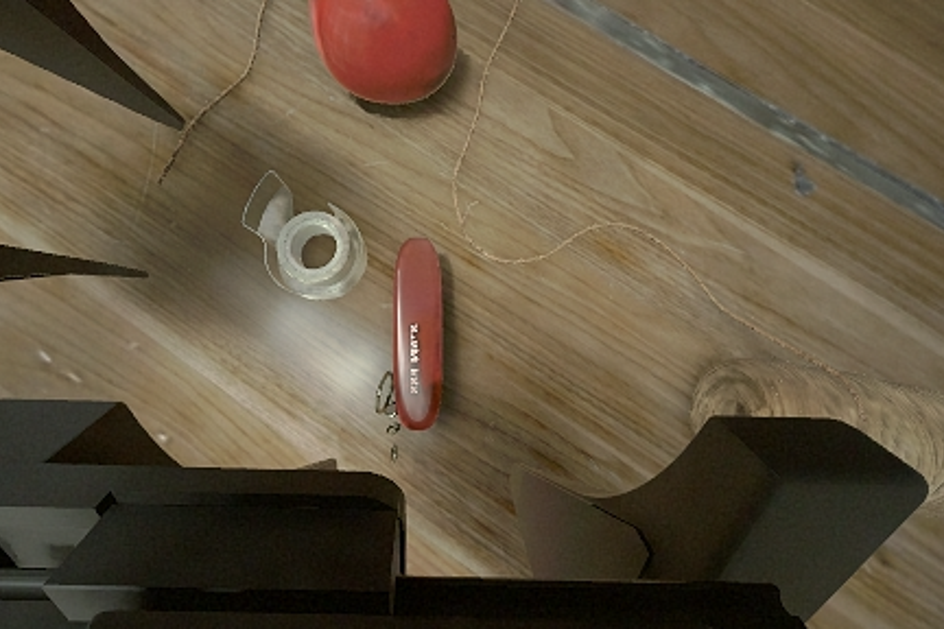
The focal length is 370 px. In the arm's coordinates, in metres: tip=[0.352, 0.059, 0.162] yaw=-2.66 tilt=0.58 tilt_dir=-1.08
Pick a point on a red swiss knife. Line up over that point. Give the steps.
Red swiss knife: pixel (420, 398)
Where the gripper would land: (426, 431)
Gap right in the image ≈ -0.004 m
Gap up in the image ≈ 0.023 m
Image right, in the arm's axes = (cos(yaw), sin(yaw)) = (cos(-2.66), sin(-2.66)) = (-0.886, -0.463)
Image up, in the arm's axes = (-sin(yaw), cos(yaw)) = (0.463, -0.886)
Move = gap right × image right + gap up × image up = -0.004 × (-0.886, -0.463) + 0.023 × (0.463, -0.886) = (0.014, -0.019) m
New position = tip + move = (0.352, 0.059) + (0.014, -0.019) = (0.366, 0.040) m
Distance to move = √(0.014² + (-0.019)²) = 0.024 m
Already lined up (within 0.02 m)? 0.024 ≥ 0.02, so no
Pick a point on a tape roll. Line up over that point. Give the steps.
Tape roll: pixel (263, 217)
Where the gripper would land: (426, 431)
Gap right in the image ≈ -0.113 m
Gap up in the image ≈ 0.135 m
Image right, in the arm's axes = (cos(yaw), sin(yaw)) = (cos(-2.66), sin(-2.66)) = (-0.886, -0.463)
Image up, in the arm's axes = (-sin(yaw), cos(yaw)) = (0.463, -0.886)
Move = gap right × image right + gap up × image up = -0.113 × (-0.886, -0.463) + 0.135 × (0.463, -0.886) = (0.163, -0.067) m
New position = tip + move = (0.352, 0.059) + (0.163, -0.067) = (0.515, -0.008) m
Distance to move = √(0.163² + (-0.067)²) = 0.176 m
Already lined up (within 0.02 m)? 0.176 ≥ 0.02, so no
